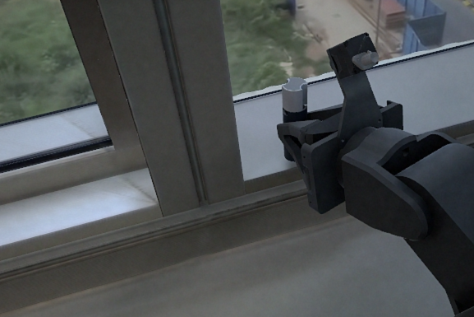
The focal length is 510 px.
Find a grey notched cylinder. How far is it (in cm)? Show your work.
Location: (296, 93)
Opposite edges: (294, 77), (294, 111)
Apparent size = 111 - 77 = 34 px
Actual size ≈ 3.2 cm
Depth = focal length * actual size / apparent size = 510 * 3.2 / 34 = 48.0 cm
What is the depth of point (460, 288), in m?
0.36
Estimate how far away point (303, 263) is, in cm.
68.8
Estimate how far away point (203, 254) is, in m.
0.58
